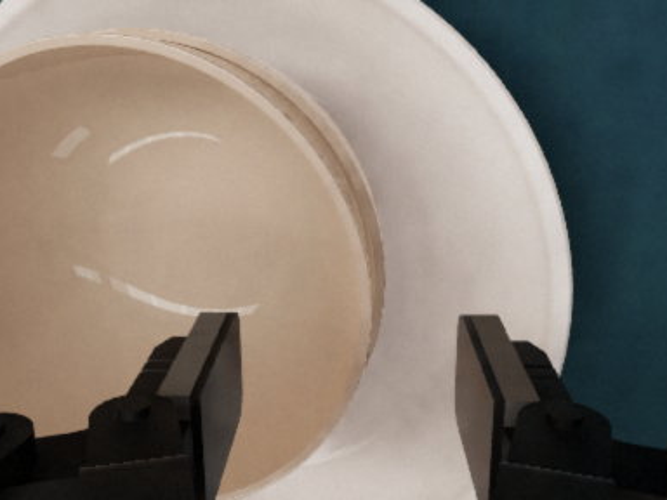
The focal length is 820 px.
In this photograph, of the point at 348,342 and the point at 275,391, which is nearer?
the point at 348,342

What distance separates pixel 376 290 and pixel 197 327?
6.1 centimetres

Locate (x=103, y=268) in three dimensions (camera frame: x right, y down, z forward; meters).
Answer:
(-0.070, 0.006, 0.247)

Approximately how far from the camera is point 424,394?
0.262 m

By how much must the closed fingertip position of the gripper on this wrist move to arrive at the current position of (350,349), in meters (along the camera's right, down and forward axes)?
(0.001, 0.001, 0.044)

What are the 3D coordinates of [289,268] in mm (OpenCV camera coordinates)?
(-13, 5, 239)

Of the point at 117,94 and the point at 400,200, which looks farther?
the point at 400,200

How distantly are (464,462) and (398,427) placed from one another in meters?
0.026

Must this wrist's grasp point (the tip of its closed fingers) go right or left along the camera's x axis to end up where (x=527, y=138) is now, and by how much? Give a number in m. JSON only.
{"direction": "right", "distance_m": 0.047}

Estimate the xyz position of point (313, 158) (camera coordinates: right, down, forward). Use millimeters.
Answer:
(-4, -19, 168)

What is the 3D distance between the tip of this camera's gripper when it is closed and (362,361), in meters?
0.030

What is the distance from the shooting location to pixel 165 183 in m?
0.240

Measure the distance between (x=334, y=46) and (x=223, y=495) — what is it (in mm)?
124

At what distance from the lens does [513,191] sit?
0.224 metres

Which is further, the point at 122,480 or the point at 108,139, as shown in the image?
the point at 108,139

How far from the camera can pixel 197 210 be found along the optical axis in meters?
0.241

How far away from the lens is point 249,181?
0.235 metres

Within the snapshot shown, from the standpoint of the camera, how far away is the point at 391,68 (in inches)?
8.90

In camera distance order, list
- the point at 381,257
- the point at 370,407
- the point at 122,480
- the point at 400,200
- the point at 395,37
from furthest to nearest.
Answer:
the point at 370,407 > the point at 400,200 > the point at 395,37 > the point at 381,257 > the point at 122,480

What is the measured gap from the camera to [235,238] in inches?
9.53

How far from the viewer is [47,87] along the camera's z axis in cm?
20.4

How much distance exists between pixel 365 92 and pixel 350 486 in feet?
0.417

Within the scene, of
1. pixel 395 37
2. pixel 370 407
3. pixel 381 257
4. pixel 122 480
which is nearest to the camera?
pixel 122 480

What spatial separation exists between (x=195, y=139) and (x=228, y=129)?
1.1 centimetres

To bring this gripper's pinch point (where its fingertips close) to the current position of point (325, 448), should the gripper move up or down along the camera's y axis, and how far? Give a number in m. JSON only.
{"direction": "down", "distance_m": 0.044}

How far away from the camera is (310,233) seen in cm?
23.1

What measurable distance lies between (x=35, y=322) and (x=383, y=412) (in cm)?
11.3
